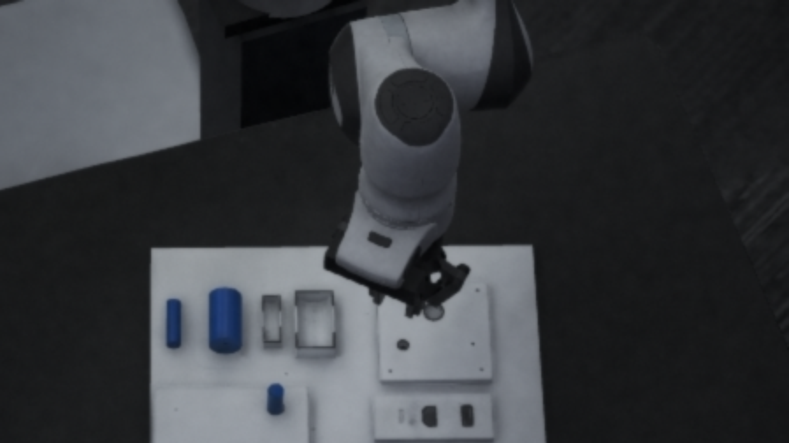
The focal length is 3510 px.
What's the distance from my viewpoint to the thin blue rod at x=171, y=331? [m] -> The thin blue rod at x=171, y=331 has a depth from the camera of 3.46 m.
Do you know how wide the large blue cylinder at x=220, y=329 is? [m] -> In reality, the large blue cylinder at x=220, y=329 is 0.03 m wide.
Give the true size of the large blue cylinder at x=220, y=329 along its longest axis. [m] -> Tip to tip, the large blue cylinder at x=220, y=329 measures about 0.07 m.
What depth does the camera see the large blue cylinder at x=220, y=329 at? [m] -> In camera coordinates, the large blue cylinder at x=220, y=329 has a depth of 3.45 m.
